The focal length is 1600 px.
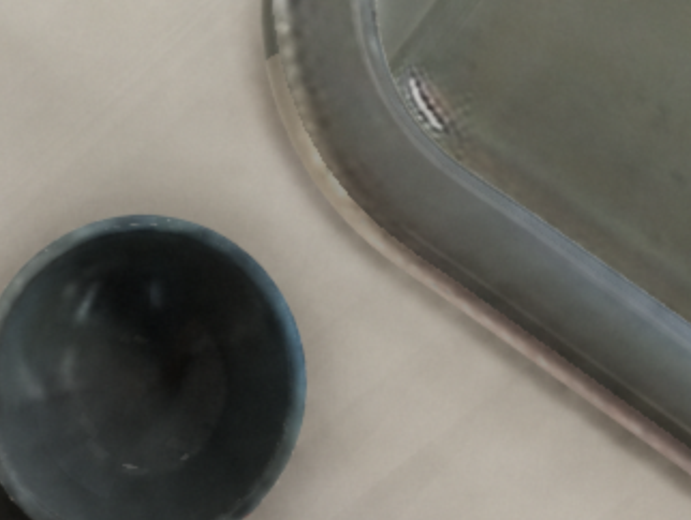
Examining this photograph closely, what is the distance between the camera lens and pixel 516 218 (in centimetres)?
20.1

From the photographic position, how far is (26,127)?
20.2 centimetres

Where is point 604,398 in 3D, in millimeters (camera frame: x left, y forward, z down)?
(-31, 199, 17)

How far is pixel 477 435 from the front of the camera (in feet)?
0.65

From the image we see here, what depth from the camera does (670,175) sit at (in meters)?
0.28

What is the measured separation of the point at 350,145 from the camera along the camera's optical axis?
7.88 inches

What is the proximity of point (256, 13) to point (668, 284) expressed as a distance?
0.10 meters

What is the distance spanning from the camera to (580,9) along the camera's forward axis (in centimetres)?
28.0

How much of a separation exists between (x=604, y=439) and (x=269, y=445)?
0.04 m

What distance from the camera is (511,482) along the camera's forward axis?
0.649 ft

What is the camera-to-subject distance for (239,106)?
205 millimetres

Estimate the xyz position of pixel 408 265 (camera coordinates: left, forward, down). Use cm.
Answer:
(-0.8, 20.1, 0.1)

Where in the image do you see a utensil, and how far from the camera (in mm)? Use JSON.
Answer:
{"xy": [76, 362], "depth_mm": 191}
